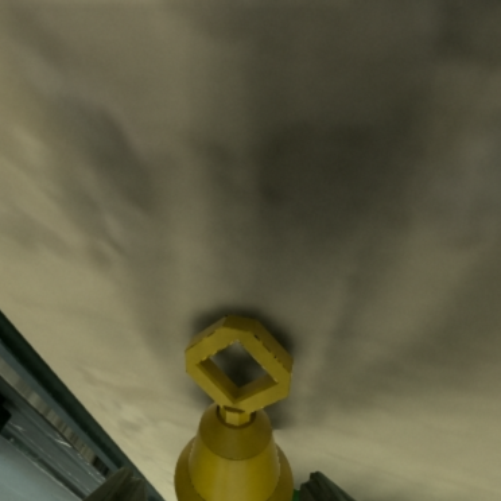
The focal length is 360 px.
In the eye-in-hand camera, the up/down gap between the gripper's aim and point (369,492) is 0.05 m down.
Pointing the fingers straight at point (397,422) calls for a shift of 0.05 m to the right and 0.01 m up.
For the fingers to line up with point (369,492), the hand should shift 0.06 m to the right.
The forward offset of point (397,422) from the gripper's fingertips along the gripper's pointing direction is 0.01 m.
